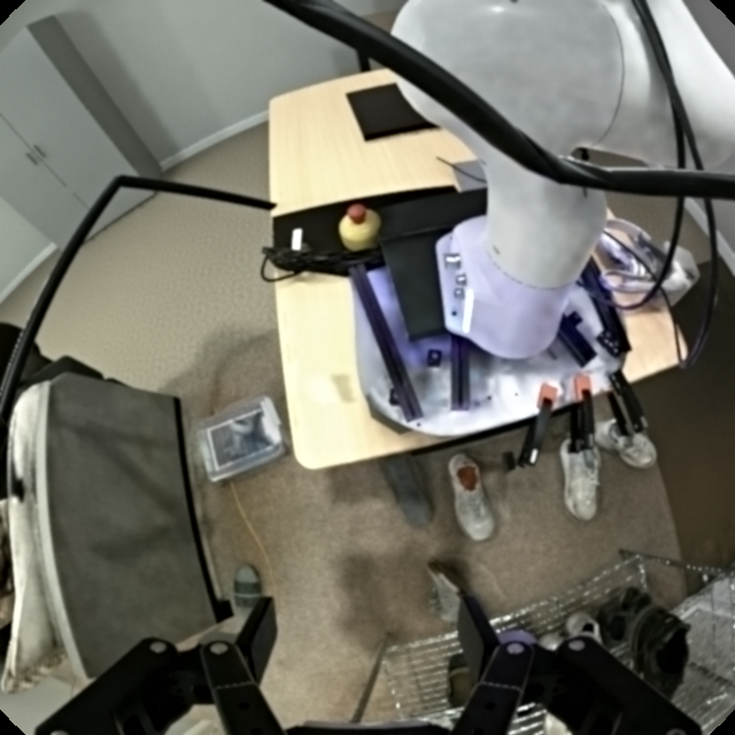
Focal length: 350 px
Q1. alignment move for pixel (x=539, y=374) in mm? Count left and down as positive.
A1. [-248, -138]

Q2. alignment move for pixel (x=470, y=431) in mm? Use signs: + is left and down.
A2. [-139, -62]

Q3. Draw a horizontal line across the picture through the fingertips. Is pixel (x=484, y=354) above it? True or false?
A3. true

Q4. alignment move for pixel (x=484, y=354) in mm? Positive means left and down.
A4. [-169, -171]

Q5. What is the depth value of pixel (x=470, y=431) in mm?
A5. 449

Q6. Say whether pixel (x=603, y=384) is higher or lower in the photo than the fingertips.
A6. higher

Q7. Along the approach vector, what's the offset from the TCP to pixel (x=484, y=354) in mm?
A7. 339

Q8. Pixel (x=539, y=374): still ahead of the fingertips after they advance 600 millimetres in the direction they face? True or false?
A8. false

